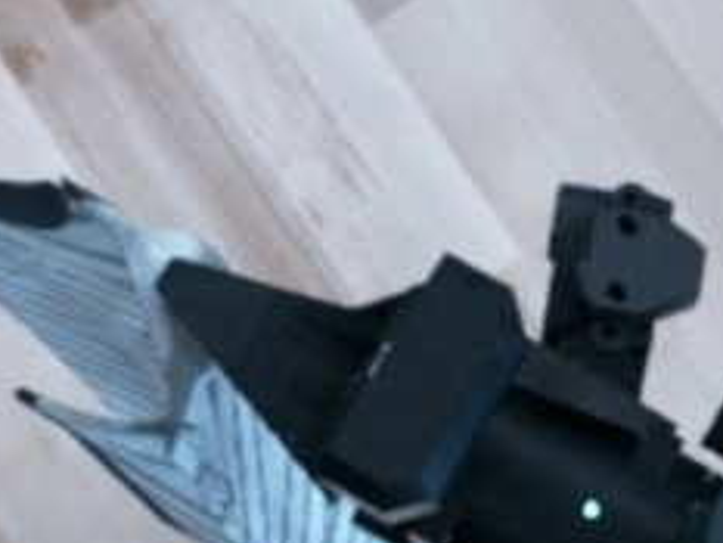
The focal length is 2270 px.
**please estimate depth for the spot at pixel (209, 330)
Options: 38.2 cm | 61.3 cm**
61.3 cm

**Along the viewing direction, how far away is the spot at pixel (612, 122)?
Options: 221.1 cm | 123.2 cm**
123.2 cm

**The spot at pixel (538, 69) and the spot at pixel (519, 420): which of them is farther from the lens?
Options: the spot at pixel (538, 69) | the spot at pixel (519, 420)**
the spot at pixel (538, 69)

**Compute the depth of the spot at pixel (615, 271) in camera coordinates.
Options: 58.3 cm | 39.2 cm**
58.3 cm

**What's the camera's distance to the spot at pixel (575, 271)?
Options: 106.3 cm | 19.4 cm | 34.2 cm | 60.3 cm**
60.3 cm

